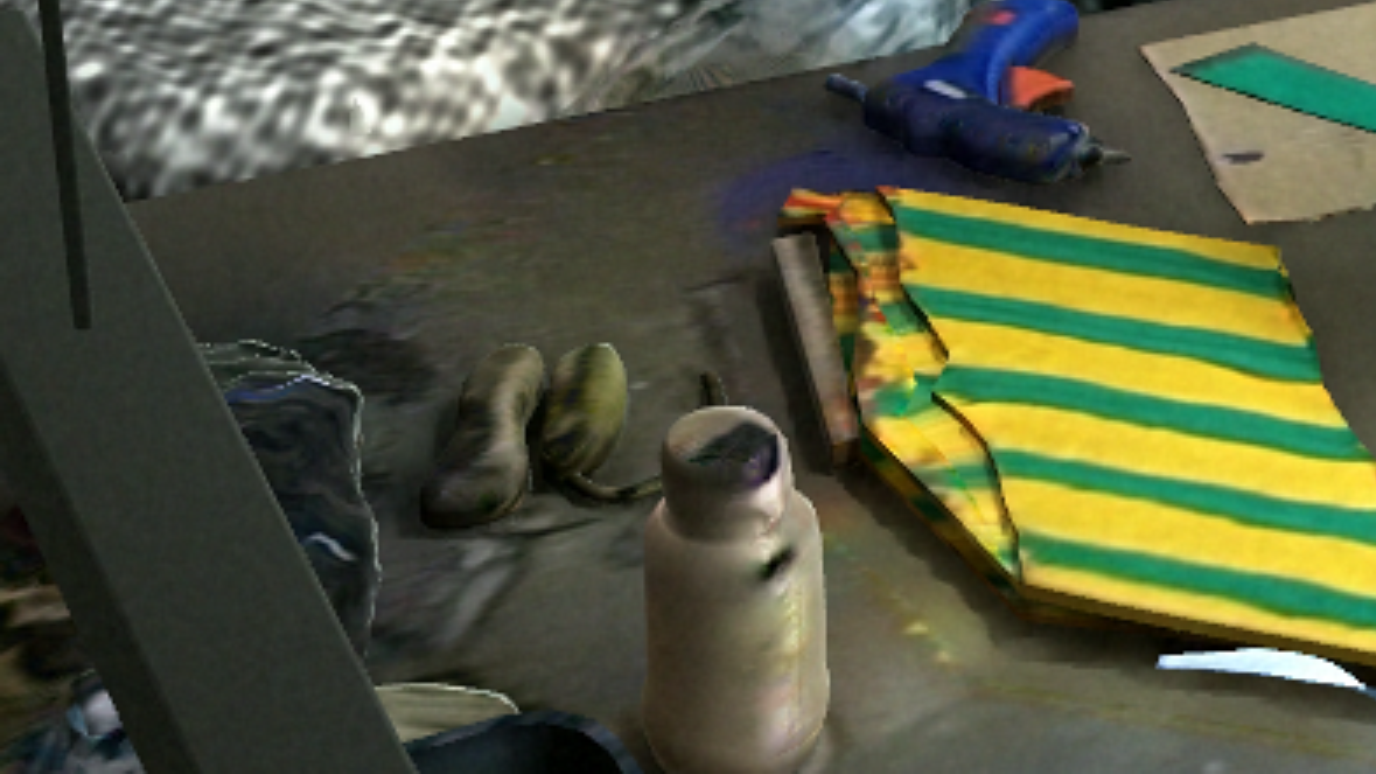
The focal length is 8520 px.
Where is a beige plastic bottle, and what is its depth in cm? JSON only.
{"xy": [702, 642], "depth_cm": 324.7}
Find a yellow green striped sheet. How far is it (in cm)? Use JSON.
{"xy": [908, 372], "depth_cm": 349.0}
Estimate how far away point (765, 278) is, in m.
3.59
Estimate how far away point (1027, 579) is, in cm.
335.6
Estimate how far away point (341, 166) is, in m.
3.67
